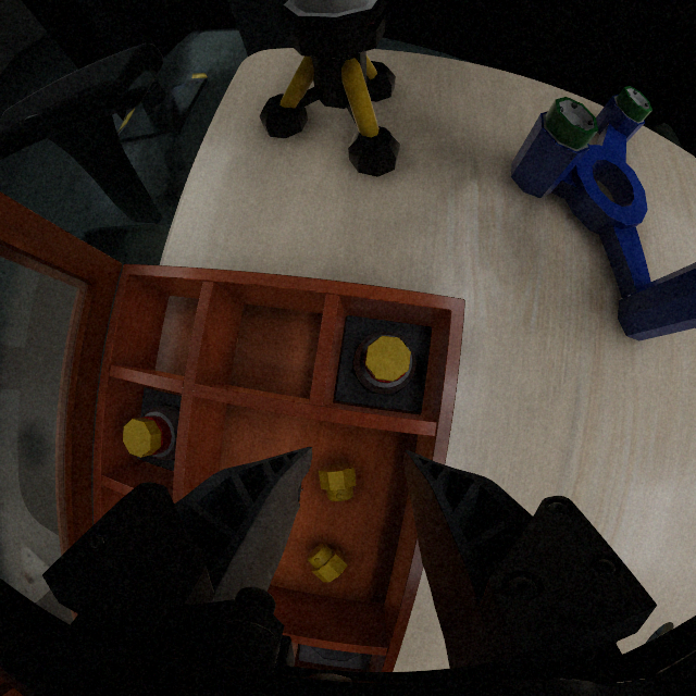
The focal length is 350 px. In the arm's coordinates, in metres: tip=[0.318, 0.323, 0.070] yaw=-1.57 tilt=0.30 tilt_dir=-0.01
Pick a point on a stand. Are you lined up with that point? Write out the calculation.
Stand: at (343, 73)
Spot straight below the gripper: (361, 428)
Error right in the picture ≈ -0.016 m
Error up in the picture ≈ 0.209 m
Picture right, in the arm's axes = (cos(yaw), sin(yaw)) = (cos(-1.57), sin(-1.57)) = (0.001, -1.000)
Picture up, in the arm's axes = (-sin(yaw), cos(yaw)) = (1.000, 0.001)
Move = error right * picture right + error up * picture up = -0.016 * (0.001, -1.000) + 0.209 * (1.000, 0.001) = (0.209, 0.016) m
New position = tip + move = (0.318, 0.323) + (0.209, 0.016) = (0.527, 0.339) m
Distance to move = sqrt(0.209^2 + 0.016^2) = 0.210 m
Lined up (within 0.02 m)? 0.210 >= 0.02, so no
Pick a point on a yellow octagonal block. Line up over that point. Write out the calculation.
Yellow octagonal block: at (389, 361)
Spot straight below the gripper: (361, 428)
Error right in the picture ≈ 0.012 m
Error up in the picture ≈ 0.036 m
Picture right, in the arm's axes = (cos(yaw), sin(yaw)) = (cos(-1.57), sin(-1.57)) = (0.001, -1.000)
Picture up, in the arm's axes = (-sin(yaw), cos(yaw)) = (1.000, 0.001)
Move = error right * picture right + error up * picture up = 0.012 * (0.001, -1.000) + 0.036 * (1.000, 0.001) = (0.036, -0.012) m
New position = tip + move = (0.318, 0.323) + (0.036, -0.012) = (0.354, 0.311) m
Distance to move = sqrt(0.036^2 + (-0.012)^2) = 0.038 m
Lined up to begin with (within 0.02 m)? 0.038 >= 0.02, so no
